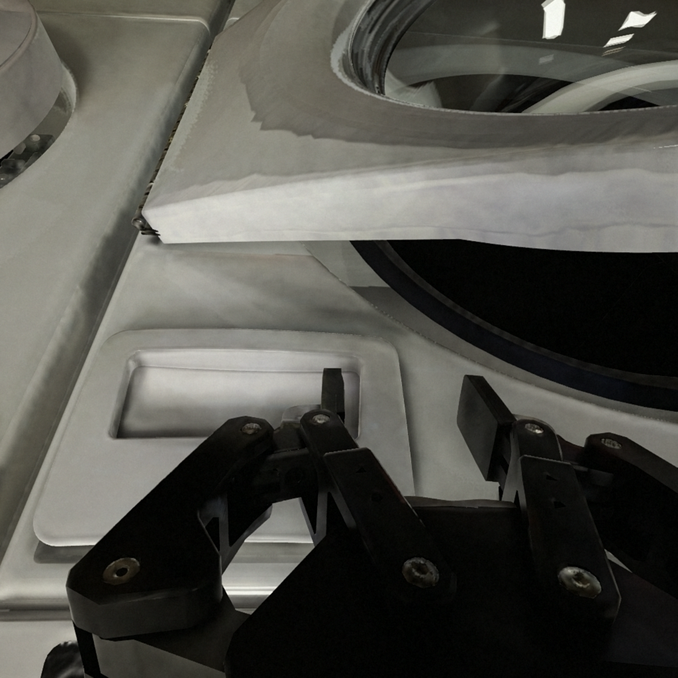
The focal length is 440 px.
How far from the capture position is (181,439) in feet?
0.56

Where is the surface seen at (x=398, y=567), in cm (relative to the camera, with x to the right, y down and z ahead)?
(1.0, 3.7, 7.0)

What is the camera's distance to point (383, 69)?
1.103 feet

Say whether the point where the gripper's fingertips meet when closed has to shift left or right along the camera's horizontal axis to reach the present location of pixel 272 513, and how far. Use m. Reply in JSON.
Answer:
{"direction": "left", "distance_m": 0.048}

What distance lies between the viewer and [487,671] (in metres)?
0.06

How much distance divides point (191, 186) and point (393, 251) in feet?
0.48

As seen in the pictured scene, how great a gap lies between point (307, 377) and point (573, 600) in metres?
0.15

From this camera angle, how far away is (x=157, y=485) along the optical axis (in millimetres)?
91

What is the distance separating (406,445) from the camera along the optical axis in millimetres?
180

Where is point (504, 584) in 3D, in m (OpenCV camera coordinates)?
(0.029, 0.043, 0.076)

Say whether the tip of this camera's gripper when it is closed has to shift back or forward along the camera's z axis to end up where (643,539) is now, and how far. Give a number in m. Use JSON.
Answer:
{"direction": "back", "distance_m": 0.058}

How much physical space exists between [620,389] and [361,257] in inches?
6.85

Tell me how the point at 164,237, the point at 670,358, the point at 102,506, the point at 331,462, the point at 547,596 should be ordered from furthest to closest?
the point at 670,358 → the point at 164,237 → the point at 102,506 → the point at 331,462 → the point at 547,596

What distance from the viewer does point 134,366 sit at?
0.20m

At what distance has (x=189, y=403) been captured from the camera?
0.630 ft

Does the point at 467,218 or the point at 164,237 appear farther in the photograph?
the point at 164,237

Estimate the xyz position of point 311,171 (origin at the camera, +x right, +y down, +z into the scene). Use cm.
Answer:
(-1.2, -7.1, 18.4)

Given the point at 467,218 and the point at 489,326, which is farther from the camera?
the point at 489,326

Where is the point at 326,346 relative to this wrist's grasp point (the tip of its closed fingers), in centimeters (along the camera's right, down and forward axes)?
(-3.0, -1.7, 3.5)

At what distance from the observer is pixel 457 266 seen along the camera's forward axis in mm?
825

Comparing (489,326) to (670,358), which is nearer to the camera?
(489,326)

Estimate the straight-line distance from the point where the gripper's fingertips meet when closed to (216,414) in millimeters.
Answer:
81

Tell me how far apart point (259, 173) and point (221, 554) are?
0.16 m

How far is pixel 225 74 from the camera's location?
11.89 inches

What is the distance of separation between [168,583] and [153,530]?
1.3cm

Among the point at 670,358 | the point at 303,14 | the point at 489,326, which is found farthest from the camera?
the point at 670,358

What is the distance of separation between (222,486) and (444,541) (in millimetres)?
48
